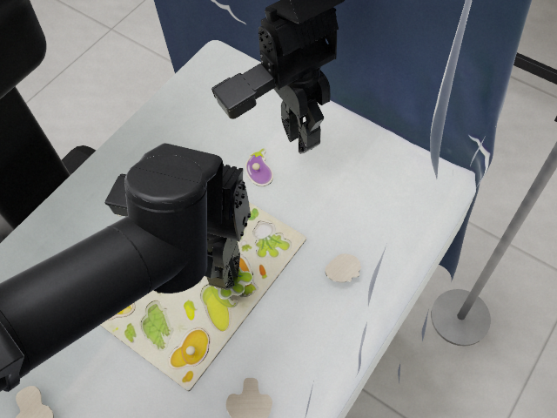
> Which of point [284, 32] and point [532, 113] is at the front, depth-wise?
point [284, 32]
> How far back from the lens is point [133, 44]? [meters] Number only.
2.25
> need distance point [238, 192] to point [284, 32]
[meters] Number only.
0.22
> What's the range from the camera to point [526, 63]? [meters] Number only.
1.90
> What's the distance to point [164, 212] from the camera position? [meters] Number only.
0.55
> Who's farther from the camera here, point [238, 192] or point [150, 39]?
point [150, 39]
